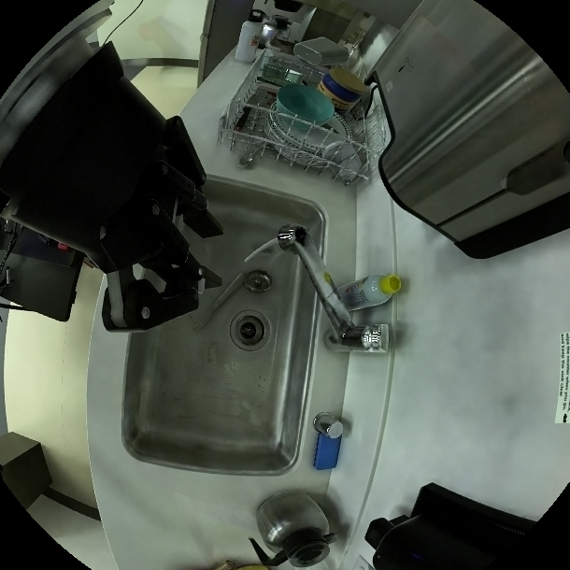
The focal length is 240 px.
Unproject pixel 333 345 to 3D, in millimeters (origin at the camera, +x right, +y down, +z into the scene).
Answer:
(108, 136, 513)

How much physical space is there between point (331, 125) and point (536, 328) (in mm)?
743

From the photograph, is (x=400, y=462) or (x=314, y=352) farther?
(x=314, y=352)

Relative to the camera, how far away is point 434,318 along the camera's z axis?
348 mm

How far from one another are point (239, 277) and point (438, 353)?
53.1 cm

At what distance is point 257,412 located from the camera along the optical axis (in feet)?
1.953

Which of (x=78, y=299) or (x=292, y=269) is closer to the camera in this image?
(x=292, y=269)

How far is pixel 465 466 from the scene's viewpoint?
19.3 cm

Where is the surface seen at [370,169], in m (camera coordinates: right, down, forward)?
(0.255, -0.346, 0.618)

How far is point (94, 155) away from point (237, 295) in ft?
2.031

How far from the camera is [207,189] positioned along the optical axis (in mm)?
609

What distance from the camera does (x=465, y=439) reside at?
0.708ft

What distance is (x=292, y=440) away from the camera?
1.688 ft

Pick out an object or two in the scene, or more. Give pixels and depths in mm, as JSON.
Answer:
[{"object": "metal sink strainer", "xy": [262, 284], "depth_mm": 665}, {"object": "steel coffee pot", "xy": [300, 525], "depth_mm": 310}, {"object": "clear plastic tub", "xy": [317, 52], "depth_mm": 584}, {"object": "utensil", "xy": [204, 320], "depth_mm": 613}]

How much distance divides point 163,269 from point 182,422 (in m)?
0.579

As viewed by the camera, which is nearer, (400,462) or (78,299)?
(400,462)

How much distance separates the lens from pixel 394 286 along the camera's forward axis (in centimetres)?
40.6

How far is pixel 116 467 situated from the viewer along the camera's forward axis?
1.097 ft
